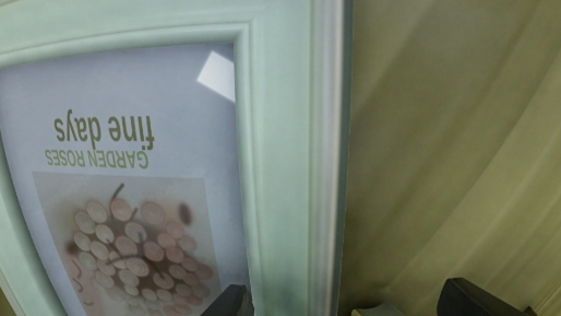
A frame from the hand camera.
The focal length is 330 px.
<question>I need to center on the spot at (394,20). Shift left or right?</question>
<answer>The answer is right.</answer>
<question>I need to center on the spot at (11,171). Shift left or right?</question>
<answer>The answer is left.</answer>
<question>To aim the TCP right at the spot at (394,20), is that up or down in the image?</question>
<answer>Should be up.</answer>
<question>From the tips of the fingers, how far forward along the approach axis is the spot at (394,20)? [centimetres] Roughly is fine.</question>
<answer>About 5 cm, forward only.</answer>
